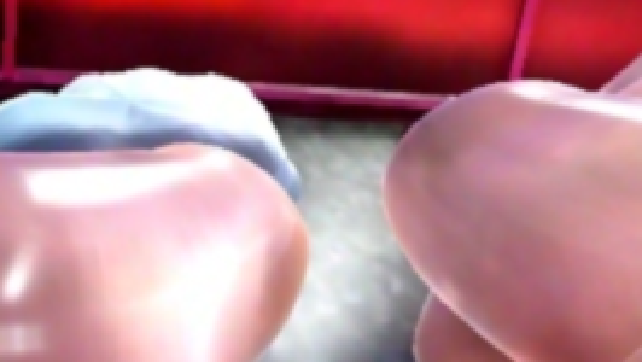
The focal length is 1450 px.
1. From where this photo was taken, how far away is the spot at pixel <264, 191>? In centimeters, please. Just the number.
34.4
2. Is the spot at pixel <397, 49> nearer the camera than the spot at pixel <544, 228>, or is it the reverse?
spot at pixel <544, 228>
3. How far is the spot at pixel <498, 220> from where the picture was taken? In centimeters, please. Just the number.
26.2
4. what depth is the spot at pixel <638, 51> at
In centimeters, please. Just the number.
54.1
